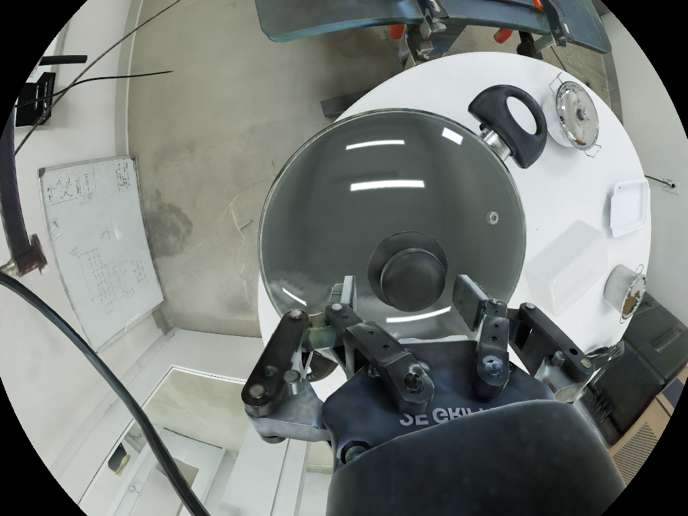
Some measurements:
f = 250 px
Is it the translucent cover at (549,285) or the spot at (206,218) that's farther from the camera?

the spot at (206,218)

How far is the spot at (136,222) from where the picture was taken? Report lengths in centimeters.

approximately 103.5 cm

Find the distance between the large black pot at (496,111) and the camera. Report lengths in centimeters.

approximately 15.7 cm

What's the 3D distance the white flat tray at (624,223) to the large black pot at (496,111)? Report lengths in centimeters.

approximately 43.2 cm

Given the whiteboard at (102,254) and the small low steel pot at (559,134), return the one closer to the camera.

the small low steel pot

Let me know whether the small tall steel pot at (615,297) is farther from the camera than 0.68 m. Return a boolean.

false

